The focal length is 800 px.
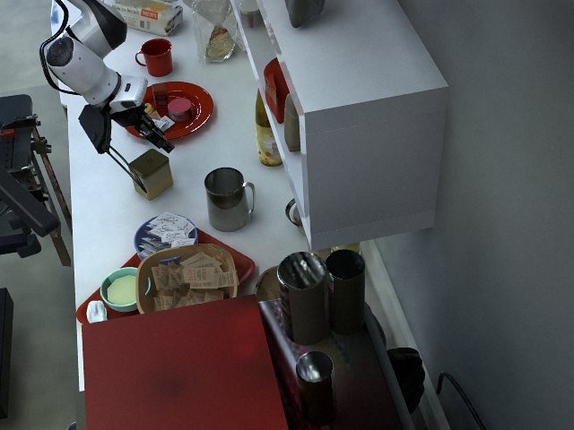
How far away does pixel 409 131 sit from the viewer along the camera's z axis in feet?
3.721

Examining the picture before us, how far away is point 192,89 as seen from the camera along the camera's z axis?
2287mm

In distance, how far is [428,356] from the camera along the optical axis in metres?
1.486

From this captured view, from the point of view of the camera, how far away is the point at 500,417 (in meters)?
1.150

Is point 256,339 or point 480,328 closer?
point 256,339

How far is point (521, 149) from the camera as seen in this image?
0.898 metres

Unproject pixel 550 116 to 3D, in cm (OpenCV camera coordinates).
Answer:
(26.5, -9.9, 81.4)

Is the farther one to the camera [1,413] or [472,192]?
[1,413]

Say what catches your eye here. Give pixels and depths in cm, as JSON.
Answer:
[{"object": "metal milk pitcher", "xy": [223, 208], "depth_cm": 186.4}, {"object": "red cup", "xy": [163, 65], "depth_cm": 234.5}, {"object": "dark cylinder", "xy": [350, 288], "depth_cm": 103.9}]

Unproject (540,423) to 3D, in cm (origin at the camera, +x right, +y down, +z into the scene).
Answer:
(31.4, 25.9, 100.2)

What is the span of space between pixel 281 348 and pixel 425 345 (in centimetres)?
47.7

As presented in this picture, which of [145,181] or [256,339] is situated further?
[145,181]

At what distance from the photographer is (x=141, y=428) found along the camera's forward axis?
3.172ft

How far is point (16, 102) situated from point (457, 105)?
5.223 ft

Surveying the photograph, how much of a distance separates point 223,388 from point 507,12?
554 mm

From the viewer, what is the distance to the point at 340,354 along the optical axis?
1.092 metres

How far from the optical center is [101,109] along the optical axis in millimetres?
1694

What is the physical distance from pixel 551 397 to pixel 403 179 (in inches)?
15.38
